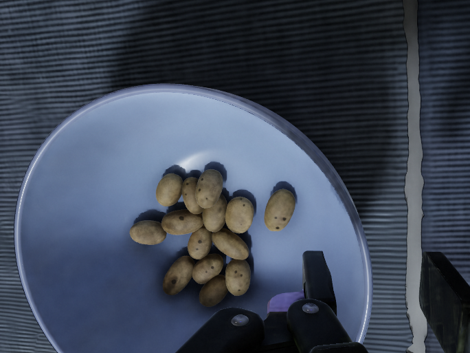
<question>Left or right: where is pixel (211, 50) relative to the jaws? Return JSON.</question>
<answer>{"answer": "left"}</answer>
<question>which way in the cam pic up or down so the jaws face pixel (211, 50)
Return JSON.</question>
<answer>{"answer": "up"}</answer>
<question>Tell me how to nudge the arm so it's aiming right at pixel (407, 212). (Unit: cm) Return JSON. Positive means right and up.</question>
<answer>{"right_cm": 3.0, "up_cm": 0.0}</answer>
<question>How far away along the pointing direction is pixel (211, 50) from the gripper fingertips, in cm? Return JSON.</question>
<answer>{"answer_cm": 8.4}</answer>
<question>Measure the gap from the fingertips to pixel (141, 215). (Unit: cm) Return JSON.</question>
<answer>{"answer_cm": 13.5}</answer>
